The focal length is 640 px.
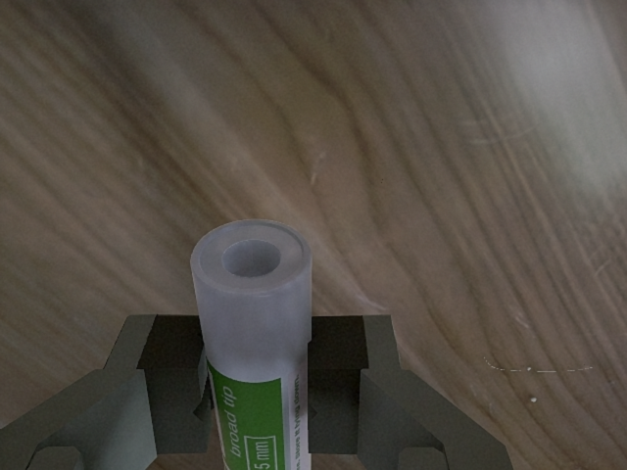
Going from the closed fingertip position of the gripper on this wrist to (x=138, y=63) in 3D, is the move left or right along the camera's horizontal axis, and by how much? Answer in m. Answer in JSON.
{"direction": "left", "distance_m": 0.042}

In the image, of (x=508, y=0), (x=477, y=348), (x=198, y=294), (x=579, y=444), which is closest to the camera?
(x=198, y=294)

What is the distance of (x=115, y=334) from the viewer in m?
0.254

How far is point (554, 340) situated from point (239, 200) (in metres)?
0.139

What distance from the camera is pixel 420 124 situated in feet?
0.652

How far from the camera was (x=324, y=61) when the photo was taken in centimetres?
18.6

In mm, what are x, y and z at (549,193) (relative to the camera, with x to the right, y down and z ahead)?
(79, -14, 214)

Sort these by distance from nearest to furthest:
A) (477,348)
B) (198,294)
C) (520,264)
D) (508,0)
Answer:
(198,294) → (508,0) → (520,264) → (477,348)

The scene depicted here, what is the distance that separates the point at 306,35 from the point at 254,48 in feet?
0.051

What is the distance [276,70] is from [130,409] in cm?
12.0

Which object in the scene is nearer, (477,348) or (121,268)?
(121,268)

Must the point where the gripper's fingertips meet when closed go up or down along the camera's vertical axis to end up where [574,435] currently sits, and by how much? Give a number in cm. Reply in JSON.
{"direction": "down", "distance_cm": 7.2}

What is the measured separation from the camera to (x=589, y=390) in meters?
0.273

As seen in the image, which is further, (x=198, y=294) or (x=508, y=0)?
(x=508, y=0)

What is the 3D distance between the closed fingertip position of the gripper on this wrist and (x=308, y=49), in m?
0.099

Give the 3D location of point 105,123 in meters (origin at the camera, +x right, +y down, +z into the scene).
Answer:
(-0.065, -0.035, 0.199)

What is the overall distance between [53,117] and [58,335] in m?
0.098

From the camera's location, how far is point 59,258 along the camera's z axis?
0.231m

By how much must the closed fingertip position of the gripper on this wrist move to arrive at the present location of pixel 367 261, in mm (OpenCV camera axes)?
(29, -10, 114)

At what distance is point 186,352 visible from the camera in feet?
0.330

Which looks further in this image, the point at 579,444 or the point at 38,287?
the point at 579,444

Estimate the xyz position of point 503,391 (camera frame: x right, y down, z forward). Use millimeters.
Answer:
(81, 67, 274)

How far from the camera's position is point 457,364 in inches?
10.39

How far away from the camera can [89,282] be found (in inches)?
9.36

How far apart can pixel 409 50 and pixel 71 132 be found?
0.107 meters

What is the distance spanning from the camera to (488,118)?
19.7 cm

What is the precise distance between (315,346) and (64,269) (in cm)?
16.1
